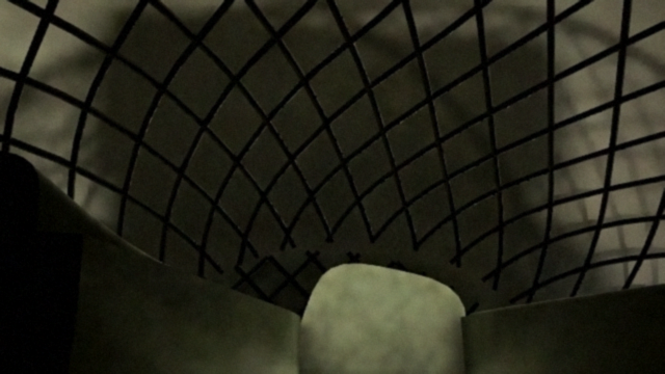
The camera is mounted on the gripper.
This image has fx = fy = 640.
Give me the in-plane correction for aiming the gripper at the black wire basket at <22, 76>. Left: 42 millimetres / up: 36 millimetres.
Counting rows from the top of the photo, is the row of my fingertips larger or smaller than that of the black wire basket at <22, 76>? Larger.
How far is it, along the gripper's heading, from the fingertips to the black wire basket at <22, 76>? Approximately 7 millimetres.
